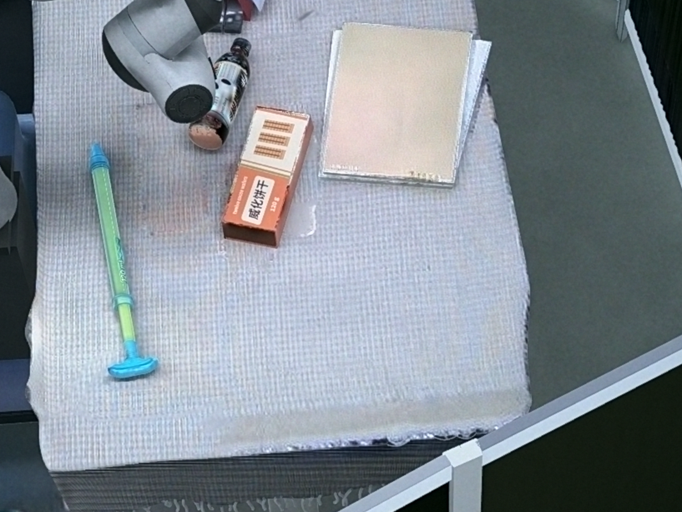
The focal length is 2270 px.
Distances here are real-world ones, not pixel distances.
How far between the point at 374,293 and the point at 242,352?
21.7 centimetres

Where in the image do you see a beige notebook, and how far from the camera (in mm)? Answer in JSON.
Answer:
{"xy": [423, 102], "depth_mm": 3540}

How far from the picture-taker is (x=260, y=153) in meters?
3.478

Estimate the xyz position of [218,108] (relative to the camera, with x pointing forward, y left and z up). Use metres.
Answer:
(3.495, 0.189, 0.226)

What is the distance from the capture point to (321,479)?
10.917 ft

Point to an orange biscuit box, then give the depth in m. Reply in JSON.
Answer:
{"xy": [248, 214], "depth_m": 3.417}

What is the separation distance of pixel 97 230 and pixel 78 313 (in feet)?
0.487

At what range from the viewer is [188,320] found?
335.8cm

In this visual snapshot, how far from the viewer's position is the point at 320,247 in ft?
11.220

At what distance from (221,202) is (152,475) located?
1.475 feet

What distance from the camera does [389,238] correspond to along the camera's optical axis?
3.424m

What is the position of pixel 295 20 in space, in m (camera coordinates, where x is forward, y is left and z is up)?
(3.660, 0.074, 0.380)

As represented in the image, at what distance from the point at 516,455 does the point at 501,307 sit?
1.233 m

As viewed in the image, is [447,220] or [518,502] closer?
[518,502]

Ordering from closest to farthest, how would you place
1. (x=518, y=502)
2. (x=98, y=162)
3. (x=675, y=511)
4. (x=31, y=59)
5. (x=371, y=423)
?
(x=518, y=502)
(x=675, y=511)
(x=371, y=423)
(x=98, y=162)
(x=31, y=59)

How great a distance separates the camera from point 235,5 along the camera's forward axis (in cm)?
366.2

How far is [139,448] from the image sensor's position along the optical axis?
3245 millimetres

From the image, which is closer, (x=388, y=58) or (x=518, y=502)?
(x=518, y=502)

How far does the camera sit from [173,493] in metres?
3.357
